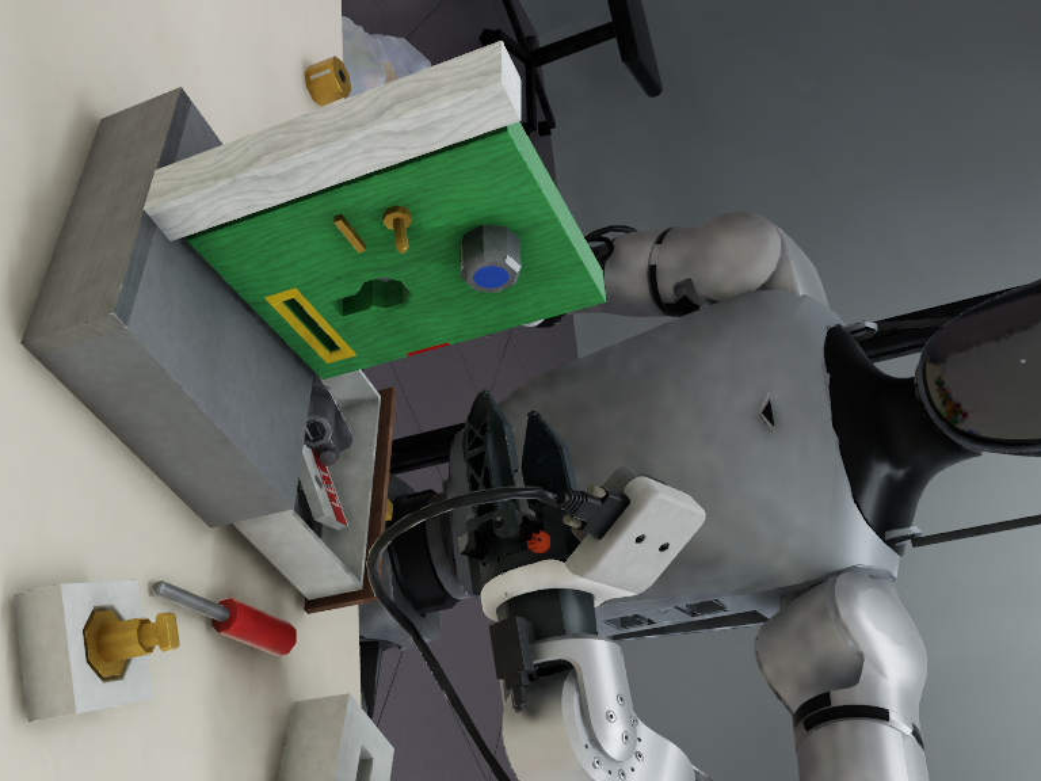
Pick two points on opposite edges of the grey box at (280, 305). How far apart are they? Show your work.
Actual size ≈ 24.6 cm
Edges: (153, 472), (475, 50)
Size in the image = √((475 − 153)² + (472 − 50)²) = 531 px
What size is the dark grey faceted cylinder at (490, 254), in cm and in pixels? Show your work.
Actual size ≈ 3.1 cm
Edges: (490, 225), (490, 292)
Size in the image = 292 − 225 = 67 px
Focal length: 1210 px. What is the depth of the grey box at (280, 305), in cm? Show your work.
Distance from the camera = focal length × actual size ÷ size in the image = 1210 × 24.6 ÷ 531 = 56.1 cm
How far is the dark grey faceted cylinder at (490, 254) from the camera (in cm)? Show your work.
Distance from the camera = focal length × actual size ÷ size in the image = 1210 × 3.1 ÷ 67 = 56.0 cm
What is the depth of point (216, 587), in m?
0.613
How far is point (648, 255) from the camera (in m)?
0.901
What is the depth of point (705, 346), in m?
0.802
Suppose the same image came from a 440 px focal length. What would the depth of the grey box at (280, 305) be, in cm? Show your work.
Distance from the camera = focal length × actual size ÷ size in the image = 440 × 24.6 ÷ 531 = 20.4 cm
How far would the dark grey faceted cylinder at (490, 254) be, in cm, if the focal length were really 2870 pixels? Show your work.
Distance from the camera = focal length × actual size ÷ size in the image = 2870 × 3.1 ÷ 67 = 132.8 cm
